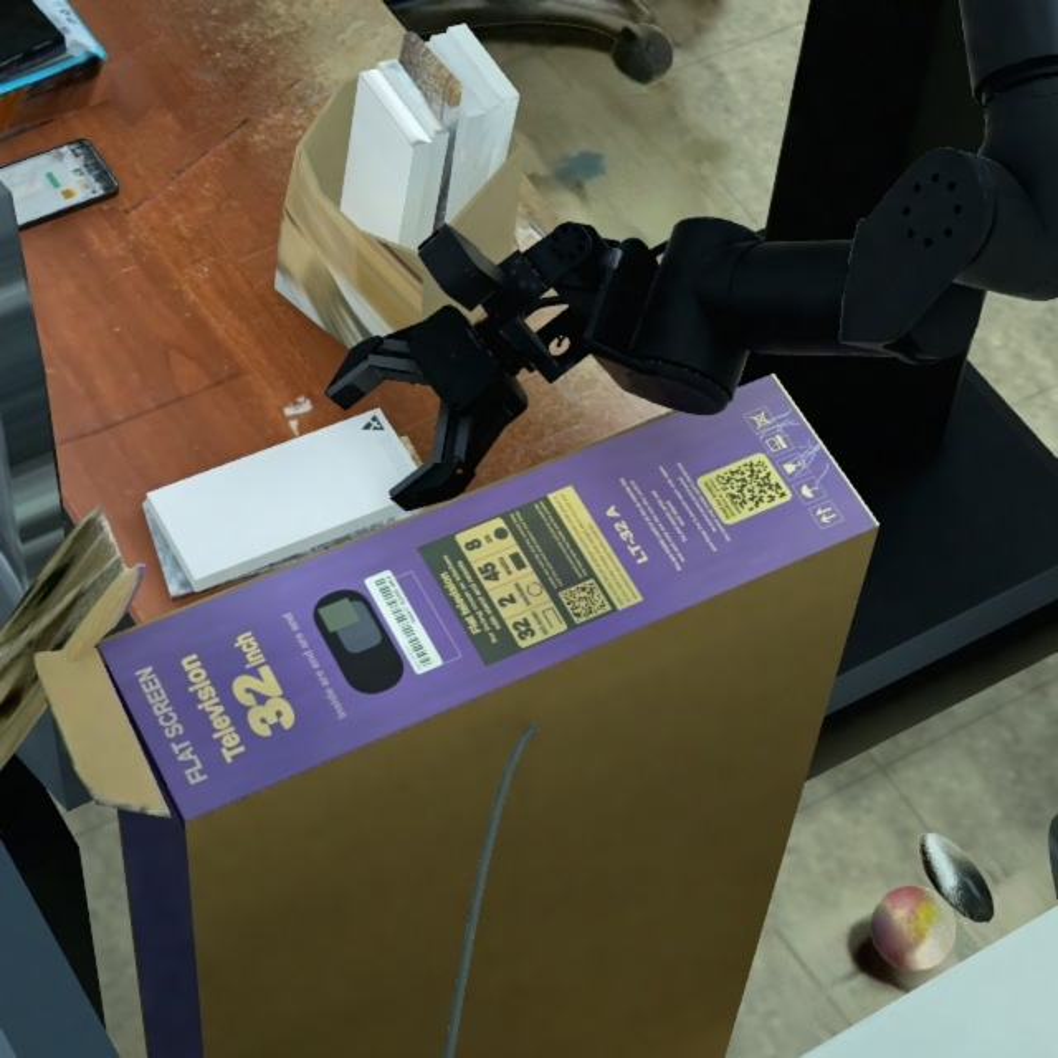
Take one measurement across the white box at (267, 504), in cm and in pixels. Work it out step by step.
Physical size ~ 18.6 cm
Edge pixels: (168, 543), (408, 451)
Size in the image = sqrt((408 - 168)**2 + (543 - 451)**2) = 257 px
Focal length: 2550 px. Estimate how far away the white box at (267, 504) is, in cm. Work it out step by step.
Depth = focal length * physical size / size in the image = 2550 * 18.6 / 257 = 184.6 cm
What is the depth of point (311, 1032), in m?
1.946
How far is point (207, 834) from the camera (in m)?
1.642
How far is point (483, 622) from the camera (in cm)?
170.9
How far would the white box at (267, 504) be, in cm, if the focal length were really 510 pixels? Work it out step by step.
Depth = focal length * physical size / size in the image = 510 * 18.6 / 257 = 36.9 cm
